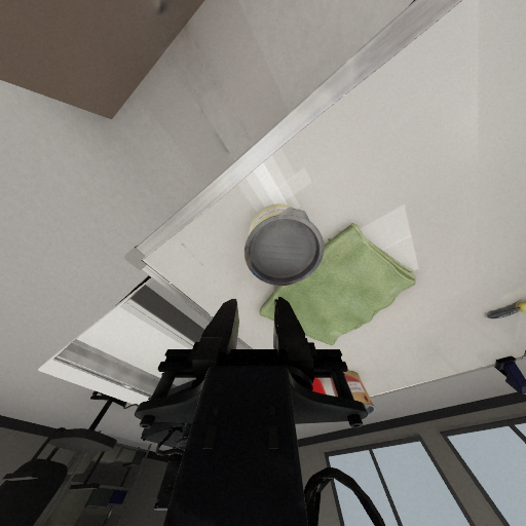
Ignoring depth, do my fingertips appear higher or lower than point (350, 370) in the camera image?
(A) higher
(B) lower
A

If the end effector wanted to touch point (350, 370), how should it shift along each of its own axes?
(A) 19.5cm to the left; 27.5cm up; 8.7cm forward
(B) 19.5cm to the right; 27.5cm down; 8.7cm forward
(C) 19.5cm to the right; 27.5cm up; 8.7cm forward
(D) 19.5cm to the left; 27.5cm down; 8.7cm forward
B

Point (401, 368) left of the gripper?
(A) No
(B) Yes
A

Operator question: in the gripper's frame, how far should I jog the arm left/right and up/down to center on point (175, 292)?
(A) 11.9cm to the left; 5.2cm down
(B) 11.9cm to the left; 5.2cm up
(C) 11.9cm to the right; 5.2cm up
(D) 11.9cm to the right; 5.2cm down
A

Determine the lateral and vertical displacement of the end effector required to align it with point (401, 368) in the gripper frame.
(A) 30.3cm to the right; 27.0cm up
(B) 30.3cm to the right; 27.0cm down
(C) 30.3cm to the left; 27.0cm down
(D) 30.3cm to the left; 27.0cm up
B

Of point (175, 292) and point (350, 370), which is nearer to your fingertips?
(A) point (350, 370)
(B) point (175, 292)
B

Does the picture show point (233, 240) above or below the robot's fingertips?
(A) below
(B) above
B

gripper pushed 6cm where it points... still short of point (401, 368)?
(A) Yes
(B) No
A

